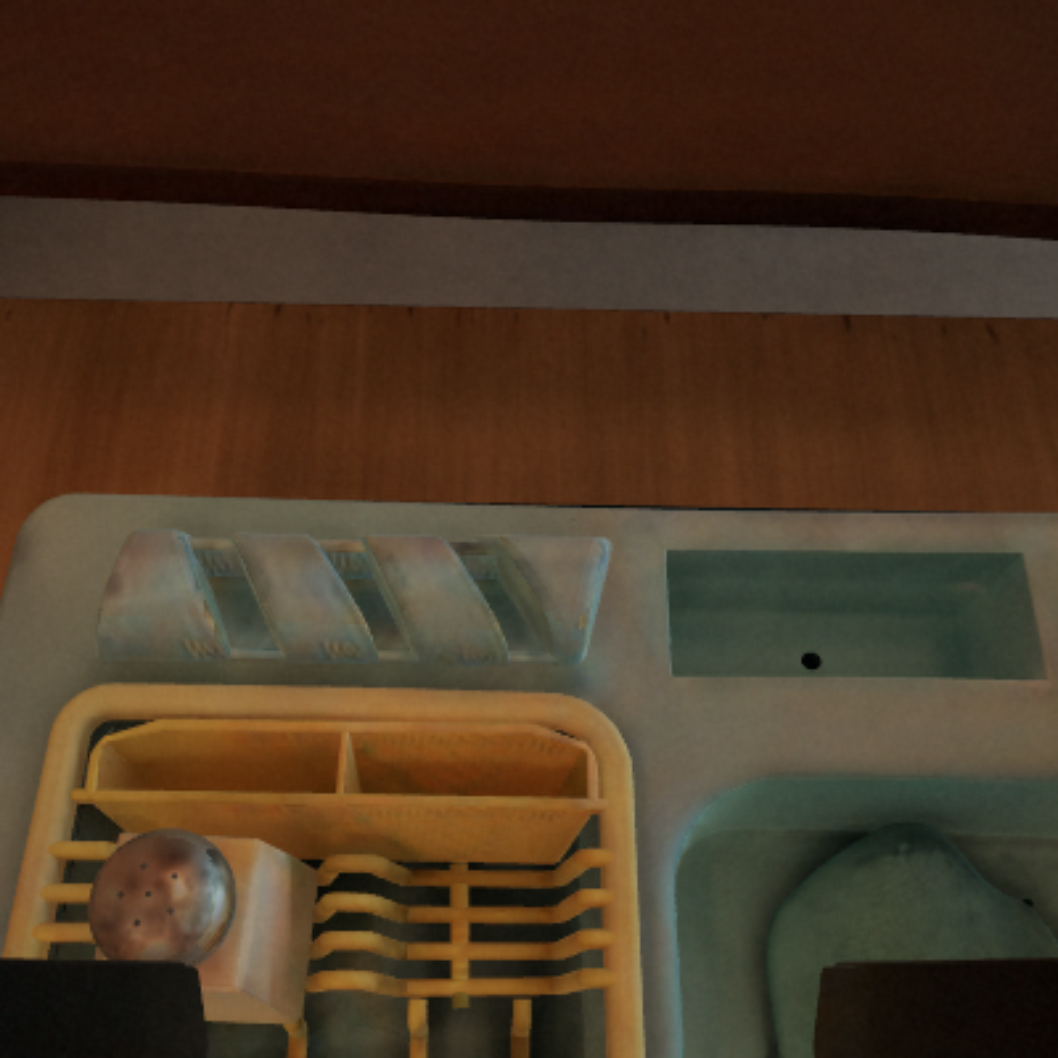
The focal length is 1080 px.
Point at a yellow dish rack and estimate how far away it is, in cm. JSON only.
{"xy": [390, 768], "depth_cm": 25.9}
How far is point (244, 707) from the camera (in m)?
0.24
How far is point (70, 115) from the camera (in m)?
0.31
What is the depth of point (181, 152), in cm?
30.7
